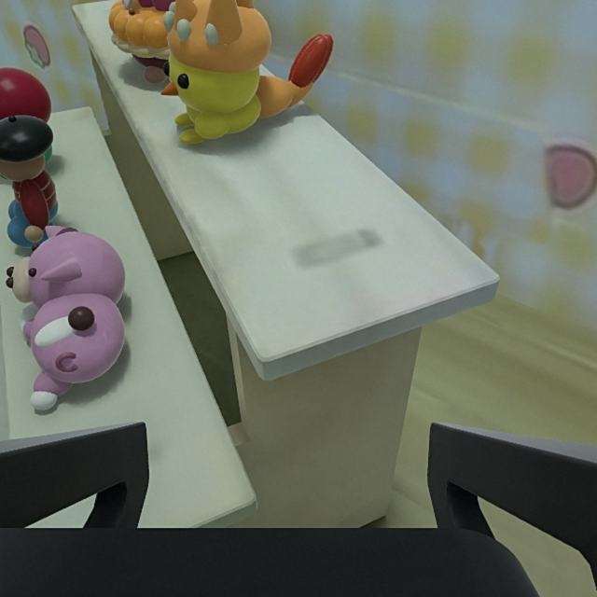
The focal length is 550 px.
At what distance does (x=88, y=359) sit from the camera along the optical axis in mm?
172

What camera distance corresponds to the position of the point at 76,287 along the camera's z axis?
0.606 feet

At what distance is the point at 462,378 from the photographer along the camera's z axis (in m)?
0.323

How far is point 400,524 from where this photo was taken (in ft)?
0.851

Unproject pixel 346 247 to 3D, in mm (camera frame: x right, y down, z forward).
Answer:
(13, -13, 146)

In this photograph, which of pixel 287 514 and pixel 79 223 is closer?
pixel 287 514

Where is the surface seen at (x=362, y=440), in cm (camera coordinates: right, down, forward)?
(2.4, 5.3, 20.8)

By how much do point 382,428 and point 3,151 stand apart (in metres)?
0.177

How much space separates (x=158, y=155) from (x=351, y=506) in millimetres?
165

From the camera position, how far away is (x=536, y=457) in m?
0.068

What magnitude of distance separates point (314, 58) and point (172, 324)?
4.25 inches

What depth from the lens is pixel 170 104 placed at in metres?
0.214

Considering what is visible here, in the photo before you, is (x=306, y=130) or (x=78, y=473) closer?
(x=78, y=473)

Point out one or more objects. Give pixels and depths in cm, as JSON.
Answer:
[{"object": "spiky crowned figurine", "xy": [199, 63], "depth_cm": 16.7}, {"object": "pink animal figurine", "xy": [79, 286], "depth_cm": 18.5}]

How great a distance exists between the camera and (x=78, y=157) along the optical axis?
0.304 meters

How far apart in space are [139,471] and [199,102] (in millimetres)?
116

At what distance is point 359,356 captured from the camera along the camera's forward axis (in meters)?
0.173

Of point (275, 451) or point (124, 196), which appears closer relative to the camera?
point (275, 451)
